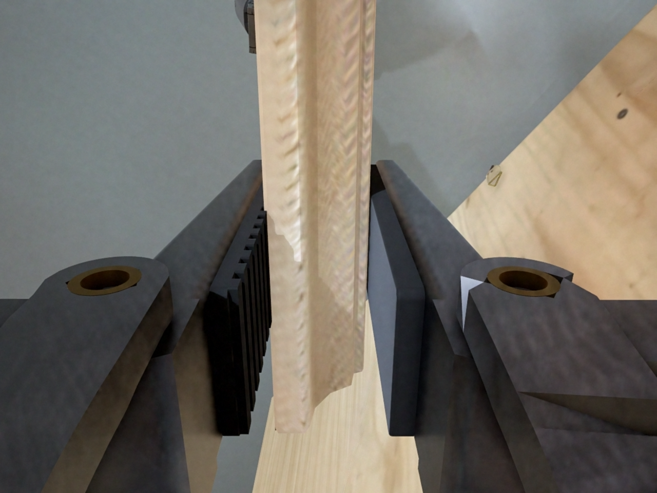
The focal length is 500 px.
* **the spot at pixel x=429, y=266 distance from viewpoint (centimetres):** 6
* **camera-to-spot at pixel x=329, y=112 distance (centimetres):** 8
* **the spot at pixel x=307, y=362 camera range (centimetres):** 9
